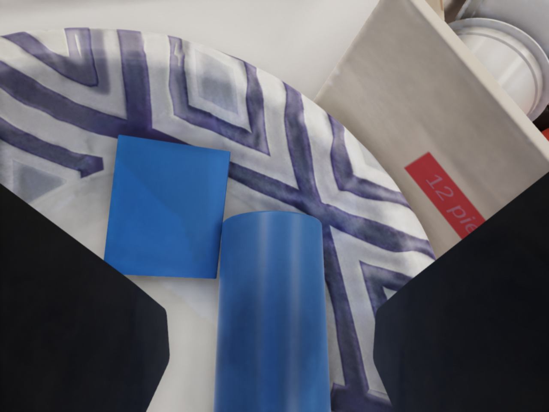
**Should the arm shift up or down, in the image from its camera, to be aimed at the blue block near x=160, y=185?**
Up, toward the blue block near x=160, y=185.

**Should the arm shift up or down, in the image from its camera, to be aimed at the point at x=481, y=92?**
Up, toward the point at x=481, y=92.

**Should the arm shift up or down, in the image from its camera, to be aimed at the point at x=149, y=137?**
Up, toward the point at x=149, y=137.

**How far is the blue block near x=160, y=185 laterally from where the fingertips are, in m?**
0.030 m left.

**whats the distance gripper tips -> the blue cylinder near x=282, y=350
In m, please.**
That's about 0.010 m.

